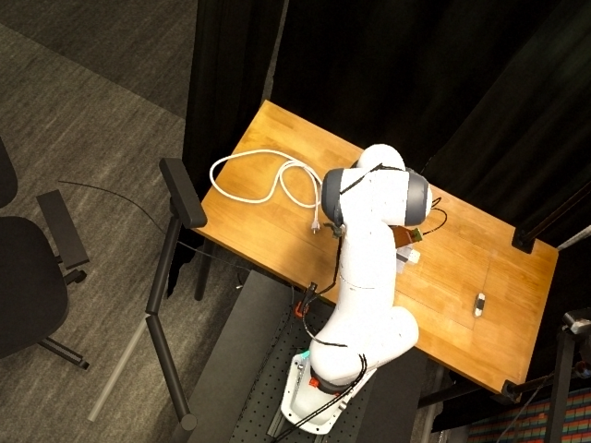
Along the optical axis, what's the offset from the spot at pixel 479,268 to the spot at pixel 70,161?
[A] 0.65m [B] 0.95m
A
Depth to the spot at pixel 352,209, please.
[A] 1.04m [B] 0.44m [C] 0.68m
A
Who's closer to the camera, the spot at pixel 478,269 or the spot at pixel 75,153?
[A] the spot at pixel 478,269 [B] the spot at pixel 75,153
A
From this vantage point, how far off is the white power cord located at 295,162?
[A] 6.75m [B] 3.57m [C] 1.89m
C
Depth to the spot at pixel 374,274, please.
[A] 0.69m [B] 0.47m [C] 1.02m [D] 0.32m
C
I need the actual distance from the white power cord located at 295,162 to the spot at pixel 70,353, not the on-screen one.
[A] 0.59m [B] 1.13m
B
